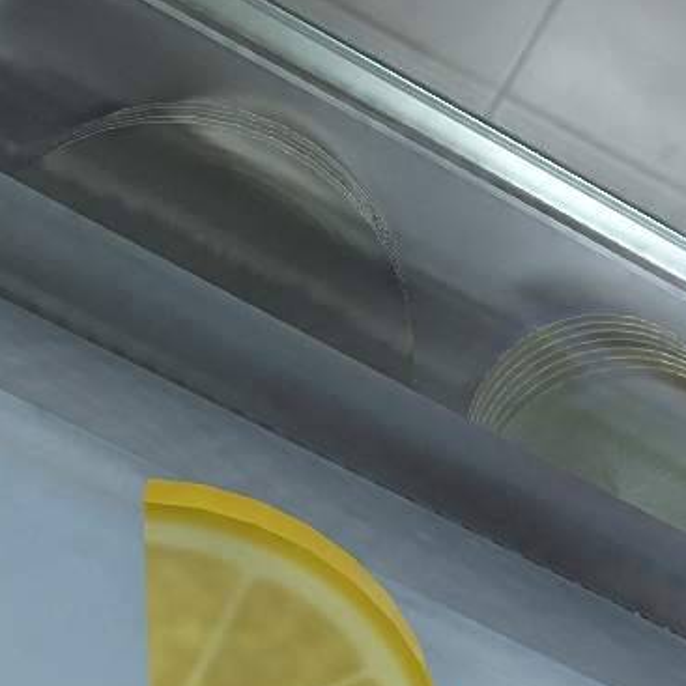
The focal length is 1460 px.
When you look at this picture and think about how far things are from the camera, which would you say is nearer, point column 473, row 408 or point column 387, row 612?
(A) point column 473, row 408
(B) point column 387, row 612
B
When you look at this picture and think about how far things are from the camera, which would you say is nearer, point column 135, row 157 or point column 17, row 597?
(A) point column 17, row 597
(B) point column 135, row 157
A
Compute the depth of point column 621, row 339 in camera coordinates.
(A) 126.0 cm
(B) 30.2 cm
(C) 257.3 cm
(D) 61.7 cm
D
Depth of point column 348, row 243 from the viewer?
(A) 59.0 cm
(B) 105.1 cm
A
So how far away from us is point column 172, row 133 in this picture?
(A) 23.1 cm
(B) 14.7 cm
(C) 36.5 cm
(D) 57.5 cm
D
Give me the direct distance from point column 621, row 339 to point column 473, row 408.
(A) 8.0 cm
(B) 3.7 cm
(C) 5.4 cm
A
